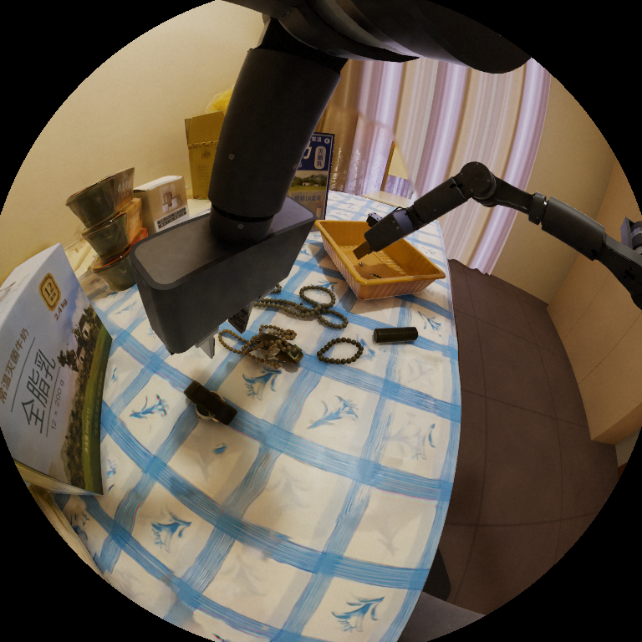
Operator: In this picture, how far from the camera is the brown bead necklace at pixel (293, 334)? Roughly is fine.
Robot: I'd say 32 centimeters.
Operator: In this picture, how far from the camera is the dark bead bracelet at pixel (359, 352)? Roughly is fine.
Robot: I'd say 34 centimeters.
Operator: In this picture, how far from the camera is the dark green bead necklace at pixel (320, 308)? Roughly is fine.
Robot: I'd say 39 centimeters.
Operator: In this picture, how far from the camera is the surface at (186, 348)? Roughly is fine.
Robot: I'd say 15 centimeters.
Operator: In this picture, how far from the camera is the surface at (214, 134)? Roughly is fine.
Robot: I'd say 65 centimeters.
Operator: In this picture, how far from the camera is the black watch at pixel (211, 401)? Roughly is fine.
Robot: I'd say 24 centimeters.
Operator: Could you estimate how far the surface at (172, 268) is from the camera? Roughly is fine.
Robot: Approximately 10 centimeters.
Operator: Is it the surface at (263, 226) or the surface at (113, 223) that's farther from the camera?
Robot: My answer is the surface at (113, 223).
